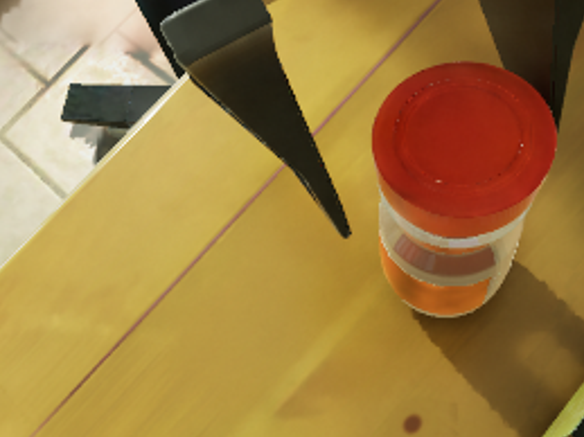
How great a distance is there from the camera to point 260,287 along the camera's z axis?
371mm

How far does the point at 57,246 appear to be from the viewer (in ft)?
1.29

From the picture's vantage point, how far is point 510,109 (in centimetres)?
23.9

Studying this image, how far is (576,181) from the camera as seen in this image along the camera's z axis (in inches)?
14.60

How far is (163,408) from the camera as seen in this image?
35.5 centimetres

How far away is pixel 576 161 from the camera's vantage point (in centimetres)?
37.4

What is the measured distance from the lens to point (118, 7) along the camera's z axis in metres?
1.54

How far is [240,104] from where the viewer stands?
189 millimetres

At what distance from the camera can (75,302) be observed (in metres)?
0.38

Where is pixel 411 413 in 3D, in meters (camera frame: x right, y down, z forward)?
(0.048, 0.084, 0.343)
